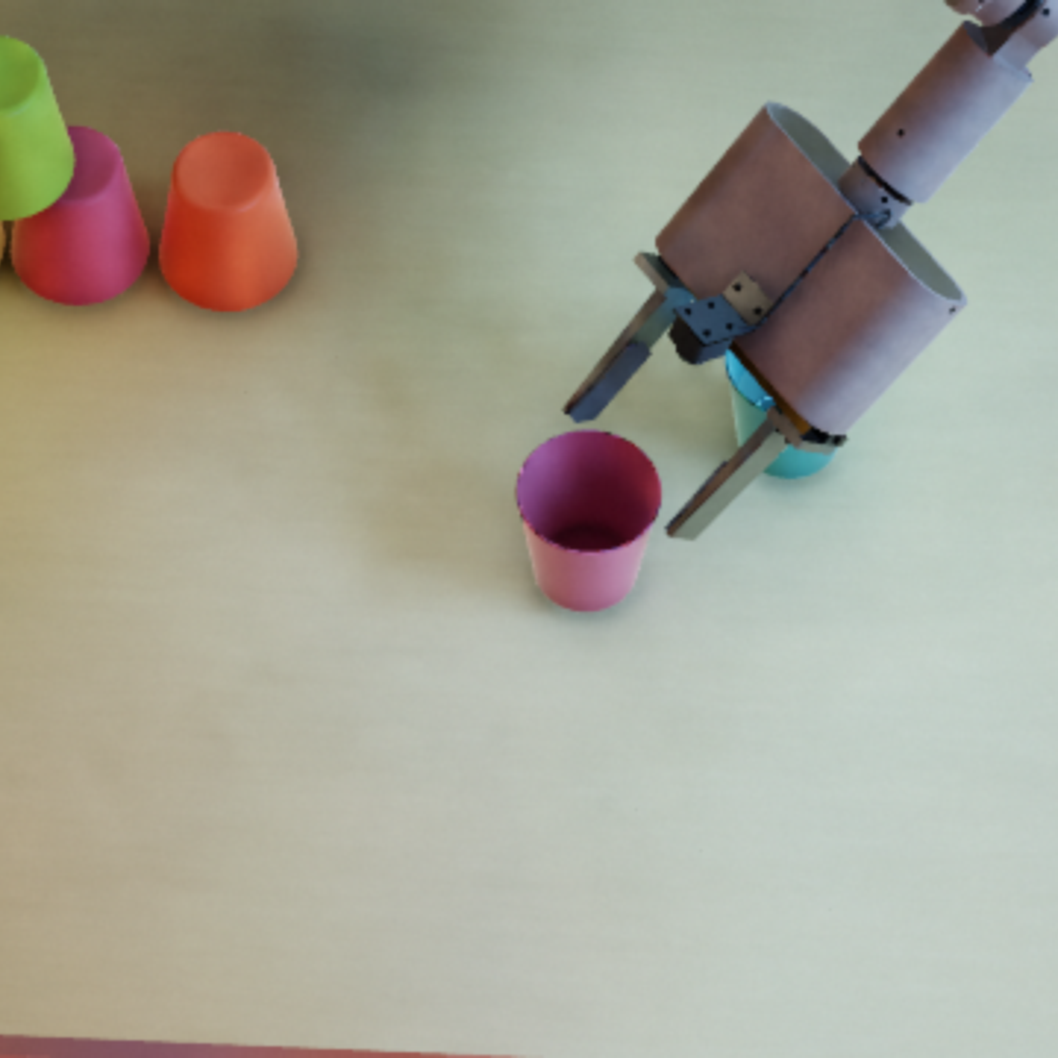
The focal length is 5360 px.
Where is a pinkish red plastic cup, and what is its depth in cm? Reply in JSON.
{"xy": [83, 227], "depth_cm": 287.7}
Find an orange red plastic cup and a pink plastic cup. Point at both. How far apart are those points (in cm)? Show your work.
Orange red plastic cup: pixel (242, 245), depth ~ 288.6 cm
Pink plastic cup: pixel (589, 501), depth ~ 284.0 cm
Gap in the image plane ~ 23.2 cm
Depth gap = 288.6 - 284.0 = 4.6 cm
Distance = sqrt(gap in the image plane**2 + depth gap**2) = sqrt(23.2**2 + 4.6**2) = 23.7 cm
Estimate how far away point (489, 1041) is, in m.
2.702
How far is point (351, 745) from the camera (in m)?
2.789
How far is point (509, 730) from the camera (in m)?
2.795
